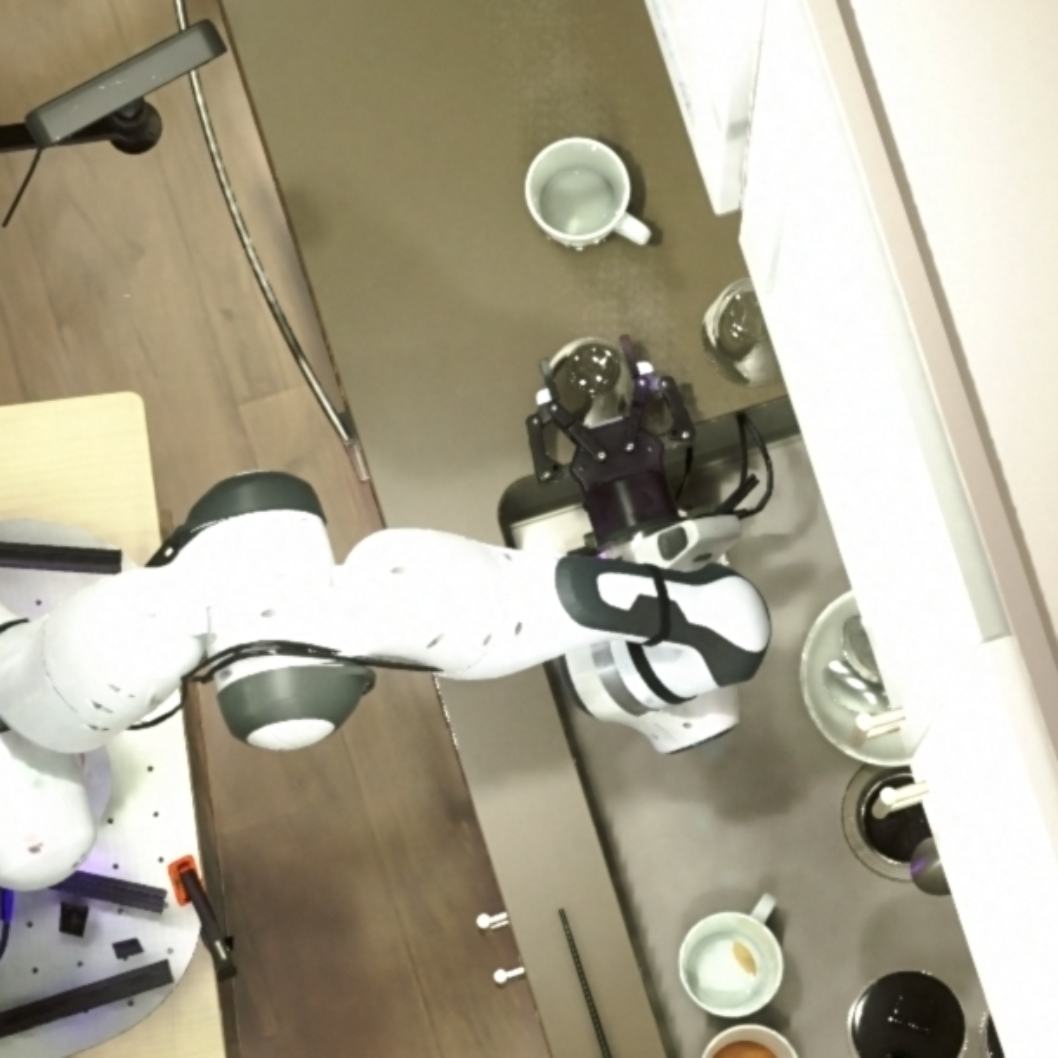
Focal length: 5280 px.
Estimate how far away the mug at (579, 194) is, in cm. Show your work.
Real size ≈ 9.7 cm
Opposite edges: (559, 140), (598, 244)
Size in the image = √((598 − 559)² + (244 − 140)²) = 111 px
Distance from the camera = focal length × real size ÷ size in the image = 5280 × 9.7 ÷ 111 = 461.4 cm
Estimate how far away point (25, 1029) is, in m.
4.59
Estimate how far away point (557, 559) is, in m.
4.19
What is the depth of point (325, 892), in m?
5.38
